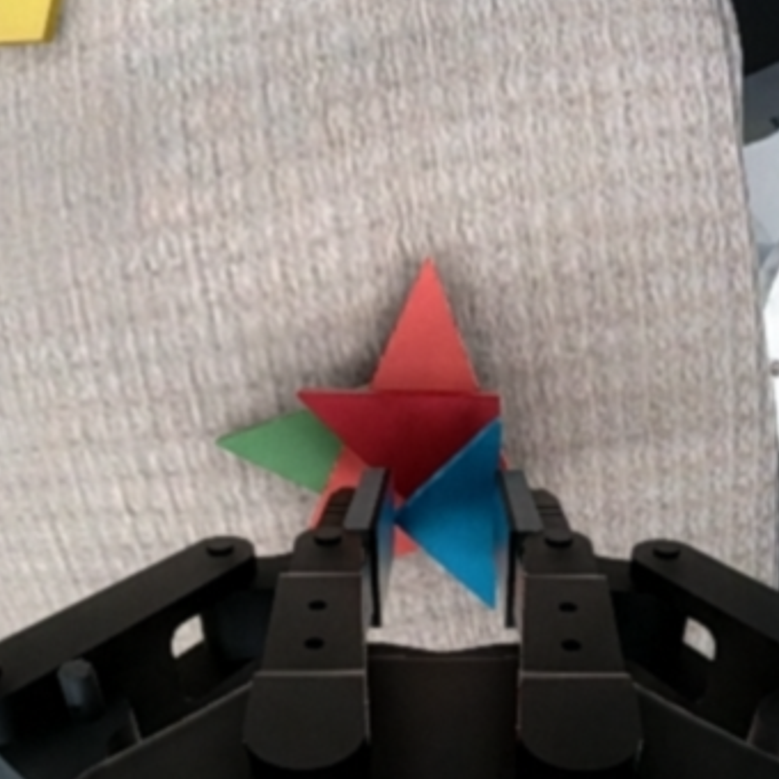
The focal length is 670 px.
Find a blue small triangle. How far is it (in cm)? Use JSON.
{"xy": [463, 530], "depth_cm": 15.7}
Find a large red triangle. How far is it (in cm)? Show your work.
Position in the image: (413, 365)
Endpoints: (424, 389), (428, 256)
Apparent span = √((428 - 424)² + (389 - 256)²) = 133 px
True span ≈ 3.3 cm
Distance from the camera = focal length × true span / apparent span = 670 × 3.3 / 133 = 16.6 cm
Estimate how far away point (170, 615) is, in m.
0.087
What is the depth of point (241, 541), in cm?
10.9
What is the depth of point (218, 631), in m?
0.102
